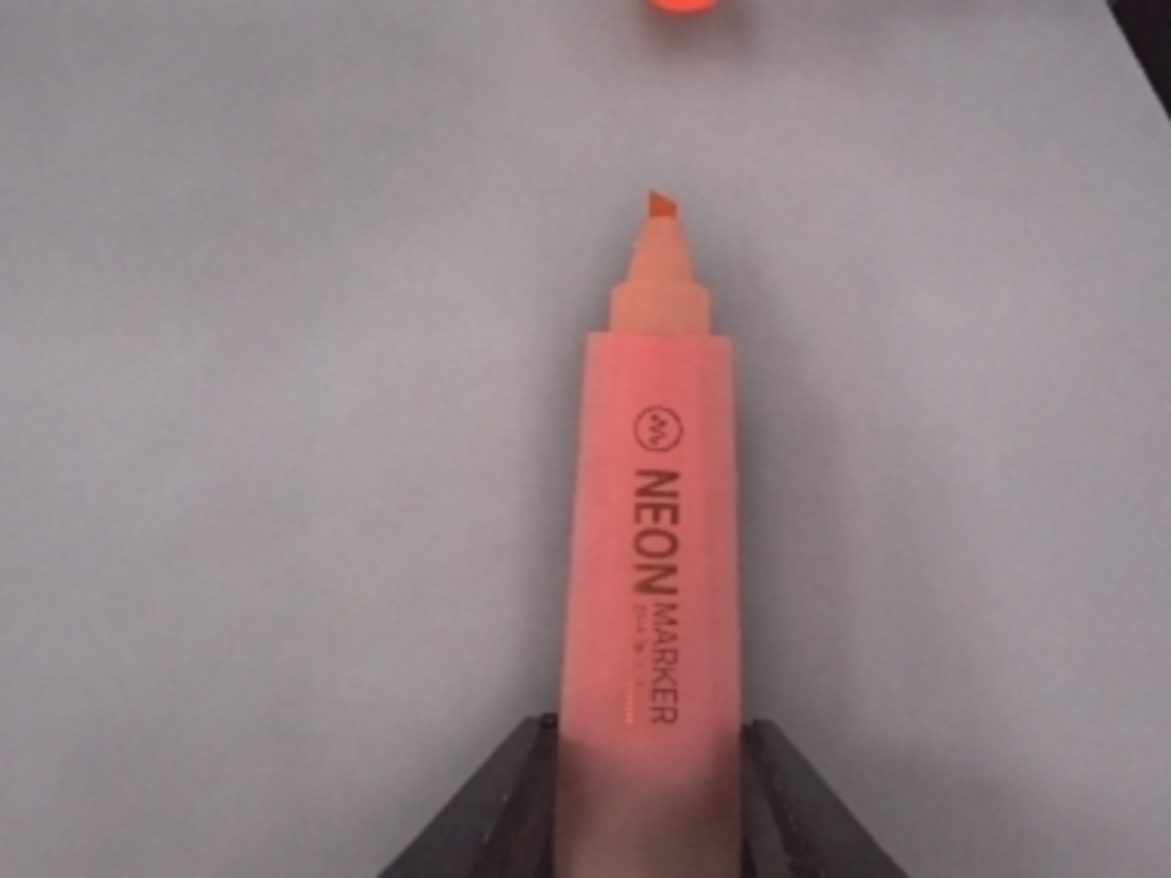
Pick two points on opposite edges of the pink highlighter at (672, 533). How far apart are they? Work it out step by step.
Physical size ≈ 2.3 cm
Endpoints: (573, 533), (737, 533)
Apparent size = 737 - 573 = 164 px
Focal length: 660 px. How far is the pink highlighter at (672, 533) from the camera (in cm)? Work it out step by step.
Depth = focal length · physical size / apparent size = 660 · 2.3 / 164 = 9.3 cm
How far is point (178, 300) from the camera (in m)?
0.12
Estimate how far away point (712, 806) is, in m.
0.08
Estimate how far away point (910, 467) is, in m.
0.11
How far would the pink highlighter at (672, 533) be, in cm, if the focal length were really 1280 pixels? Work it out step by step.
Depth = focal length · physical size / apparent size = 1280 · 2.3 / 164 = 18.0 cm
